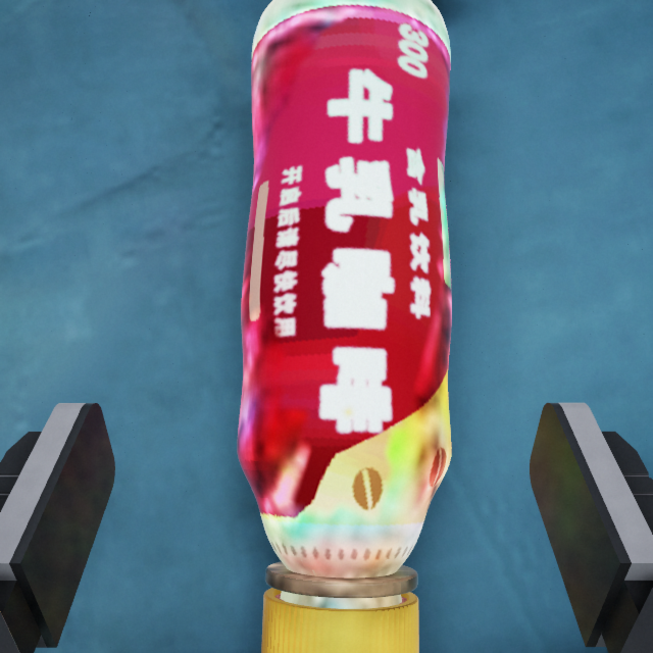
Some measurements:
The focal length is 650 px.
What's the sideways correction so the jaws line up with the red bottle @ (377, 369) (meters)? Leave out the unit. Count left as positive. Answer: -0.012
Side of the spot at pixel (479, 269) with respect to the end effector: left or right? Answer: right
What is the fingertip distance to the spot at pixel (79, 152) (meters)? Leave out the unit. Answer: 0.131
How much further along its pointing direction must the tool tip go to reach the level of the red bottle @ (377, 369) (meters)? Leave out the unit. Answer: 0.011
